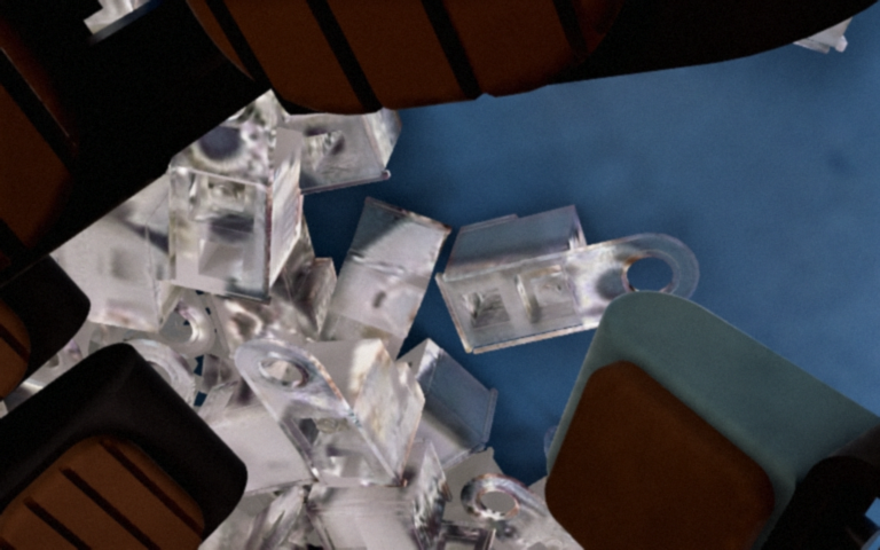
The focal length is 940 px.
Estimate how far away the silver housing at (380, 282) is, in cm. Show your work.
Real span ≈ 1.6 cm
Opposite edges: (341, 268), (422, 297)
Span in pixels = √((422 − 341)² + (297 − 268)²) = 86 px
Depth = focal length × real span / span in pixels = 940 × 1.6 / 86 = 17.5 cm
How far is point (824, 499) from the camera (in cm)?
7.0
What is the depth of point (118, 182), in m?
0.04
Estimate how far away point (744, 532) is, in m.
0.07
